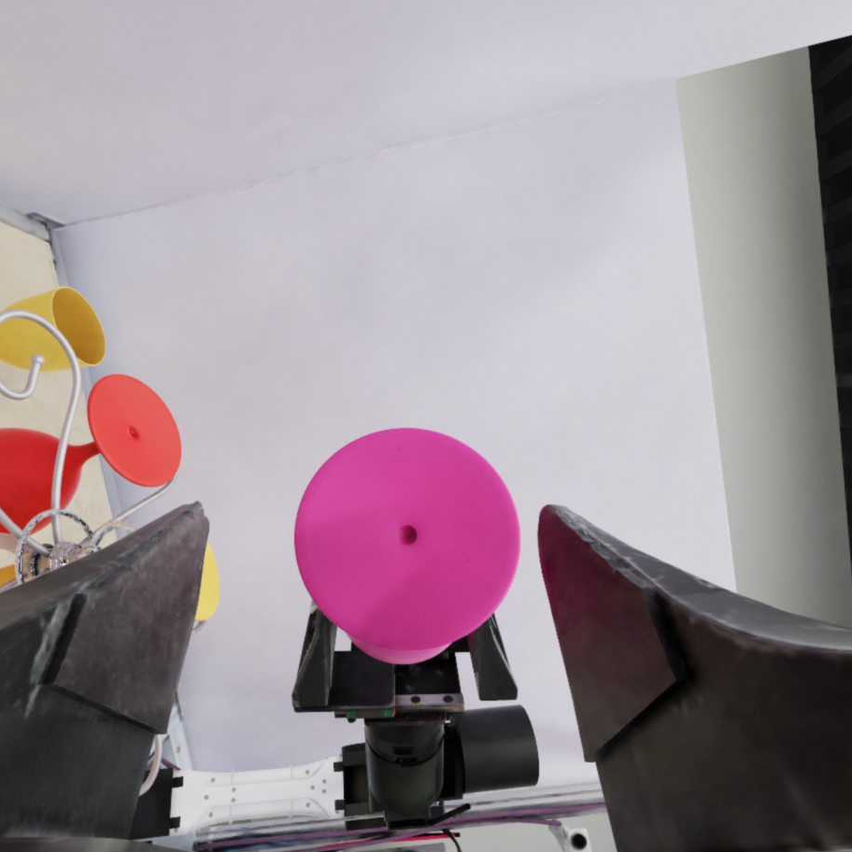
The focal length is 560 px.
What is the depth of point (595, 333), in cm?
82.2
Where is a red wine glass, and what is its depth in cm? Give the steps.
Position in the image: (123, 438)
Edge pixels: (97, 381), (120, 475)
Apparent size = √((120 - 97)² + (475 - 381)²) = 97 px
Real size ≈ 5.9 cm
Distance = focal length × real size / apparent size = 560 × 5.9 / 97 = 34.1 cm
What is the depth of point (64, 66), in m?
0.550
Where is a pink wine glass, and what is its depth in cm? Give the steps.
Position in the image: (416, 498)
Edge pixels: (327, 459), (487, 619)
Apparent size = √((487 - 327)² + (619 - 459)²) = 226 px
Real size ≈ 7.5 cm
Distance = focal length × real size / apparent size = 560 × 7.5 / 226 = 18.6 cm
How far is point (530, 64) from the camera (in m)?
0.688
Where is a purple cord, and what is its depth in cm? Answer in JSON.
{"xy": [356, 844], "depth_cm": 88.7}
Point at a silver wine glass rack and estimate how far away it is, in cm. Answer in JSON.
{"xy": [38, 564], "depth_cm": 28.2}
